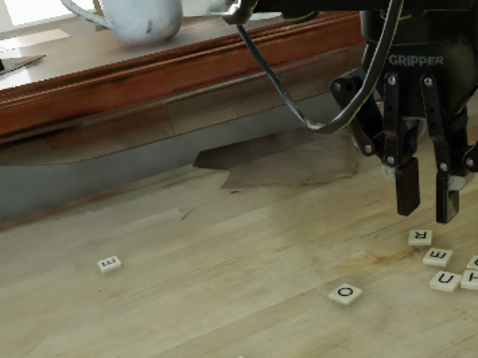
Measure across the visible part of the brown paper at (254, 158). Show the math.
Real size: about 20.4 cm
Edges: (194, 162), (356, 152)
Size in pixels = sqrt((356 - 194)^2 + (162 - 152)^2) = 162 px
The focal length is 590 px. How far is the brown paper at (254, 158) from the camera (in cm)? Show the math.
Distance from the camera = focal length * real size / size in pixels = 590 * 20.4 / 162 = 74.3 cm
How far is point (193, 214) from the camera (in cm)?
61.3
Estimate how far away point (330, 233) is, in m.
0.53
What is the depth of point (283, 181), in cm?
64.9
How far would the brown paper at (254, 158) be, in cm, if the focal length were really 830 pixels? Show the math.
Distance from the camera = focal length * real size / size in pixels = 830 * 20.4 / 162 = 104.5 cm
